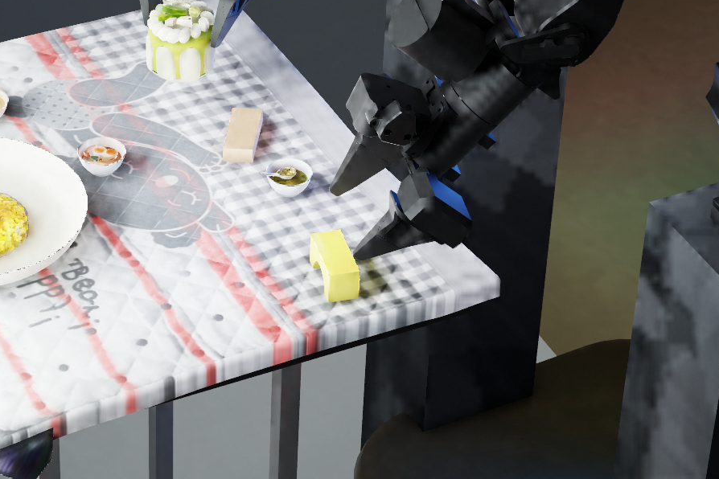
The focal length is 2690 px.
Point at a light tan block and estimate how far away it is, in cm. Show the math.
Location: (246, 118)
Edges: (226, 131), (258, 138)
Size in pixels = √((258 - 226)² + (138 - 131)²) = 33 px
True size ≈ 2.9 cm
Distance from the camera = focal length × true size / size in pixels = 2690 × 2.9 / 33 = 236.4 cm
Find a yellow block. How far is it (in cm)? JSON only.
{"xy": [341, 272], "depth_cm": 224.8}
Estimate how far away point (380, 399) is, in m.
3.079
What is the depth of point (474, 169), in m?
2.798
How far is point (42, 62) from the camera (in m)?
2.528
